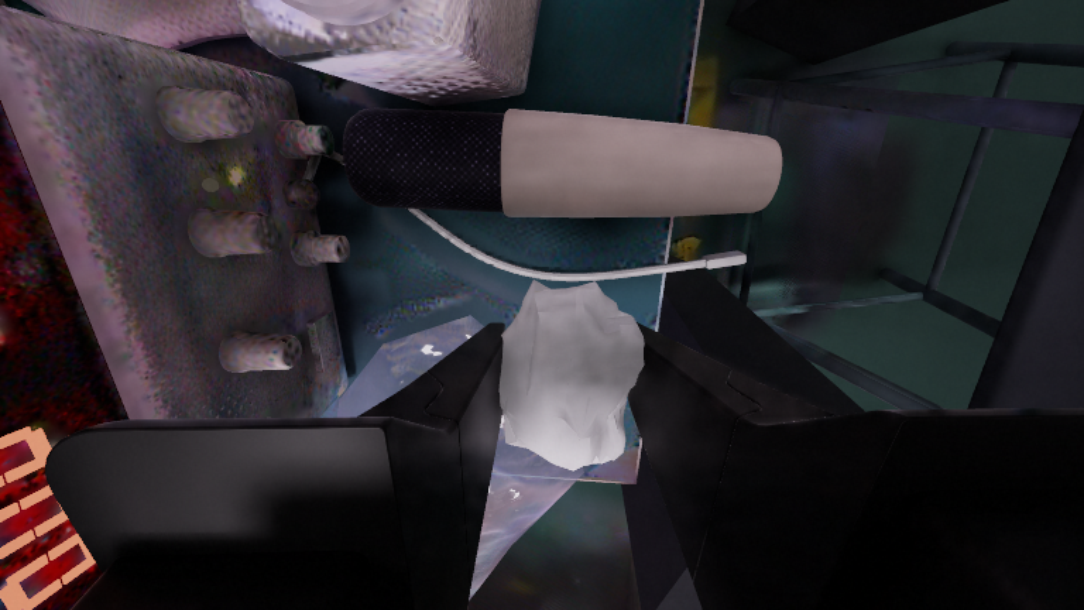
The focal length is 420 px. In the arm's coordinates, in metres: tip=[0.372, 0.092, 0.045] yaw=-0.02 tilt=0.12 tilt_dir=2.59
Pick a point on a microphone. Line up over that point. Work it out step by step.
Microphone: pixel (443, 154)
Going straight down, the gripper lands at: (559, 273)
Error right in the picture ≈ -0.037 m
Error up in the picture ≈ 0.045 m
Picture right, in the arm's axes = (cos(yaw), sin(yaw)) = (cos(-0.02), sin(-0.02)) = (1.000, -0.020)
Picture up, in the arm's axes = (-sin(yaw), cos(yaw)) = (0.020, 1.000)
Move = error right × picture right + error up × picture up = -0.037 × (1.000, -0.020) + 0.045 × (0.020, 1.000) = (-0.036, 0.046) m
New position = tip + move = (0.372, 0.092) + (-0.036, 0.046) = (0.336, 0.138) m
Distance to move = √((-0.036)² + 0.046²) = 0.058 m
Lined up before the move (within 0.02 m)? 0.058 ≥ 0.02, so no
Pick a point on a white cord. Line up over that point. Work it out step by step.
White cord: pixel (741, 257)
Going straight down, the gripper lands at: (559, 273)
Error right in the picture ≈ 0.071 m
Error up in the picture ≈ 0.009 m
Picture right, in the arm's axes = (cos(yaw), sin(yaw)) = (cos(-0.02), sin(-0.02)) = (1.000, -0.020)
Picture up, in the arm's axes = (-sin(yaw), cos(yaw)) = (0.020, 1.000)
Move = error right × picture right + error up × picture up = 0.071 × (1.000, -0.020) + 0.009 × (0.020, 1.000) = (0.071, 0.008) m
New position = tip + move = (0.372, 0.092) + (0.071, 0.008) = (0.443, 0.100) m
Distance to move = √(0.071² + 0.008²) = 0.071 m
Lined up before the move (within 0.02 m)? 0.071 ≥ 0.02, so no
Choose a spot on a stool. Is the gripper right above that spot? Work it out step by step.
Stool: pixel (1033, 360)
Going straight down, the gripper lands at: (559, 273)
Error right in the picture ≈ 0.358 m
Error up in the picture ≈ -0.093 m
Picture right, in the arm's axes = (cos(yaw), sin(yaw)) = (cos(-0.02), sin(-0.02)) = (1.000, -0.020)
Picture up, in the arm's axes = (-sin(yaw), cos(yaw)) = (0.020, 1.000)
Move = error right × picture right + error up × picture up = 0.358 × (1.000, -0.020) + (-0.093) × (0.020, 1.000) = (0.356, -0.100) m
New position = tip + move = (0.372, 0.092) + (0.356, -0.100) = (0.728, -0.008) m
Distance to move = √(0.356² + (-0.100)²) = 0.370 m
Lined up (within 0.02 m)? 0.370 ≥ 0.02, so no
